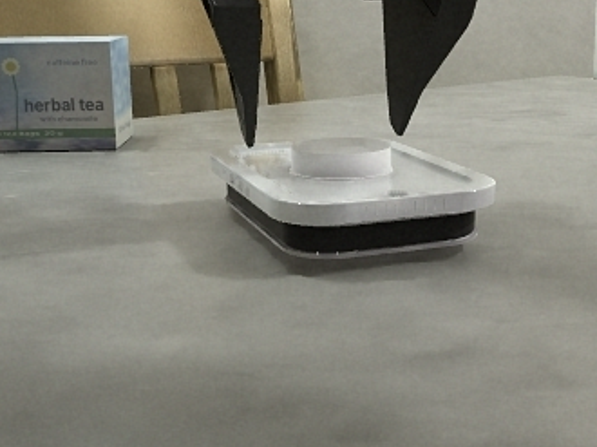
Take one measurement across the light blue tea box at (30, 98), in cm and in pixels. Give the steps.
Actual span ≈ 8.4 cm
Opposite edges: (29, 36), (31, 151)
Span in the image = √((31 − 29)² + (151 − 36)²) = 115 px
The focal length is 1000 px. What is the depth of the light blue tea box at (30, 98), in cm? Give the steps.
Distance from the camera = focal length × actual span ÷ span in the image = 1000 × 8.4 ÷ 115 = 73.0 cm
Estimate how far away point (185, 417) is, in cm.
28.5
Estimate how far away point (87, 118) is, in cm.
72.2
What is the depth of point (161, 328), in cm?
35.7
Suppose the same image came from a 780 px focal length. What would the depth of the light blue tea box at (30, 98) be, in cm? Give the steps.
Distance from the camera = focal length × actual span ÷ span in the image = 780 × 8.4 ÷ 115 = 57.0 cm
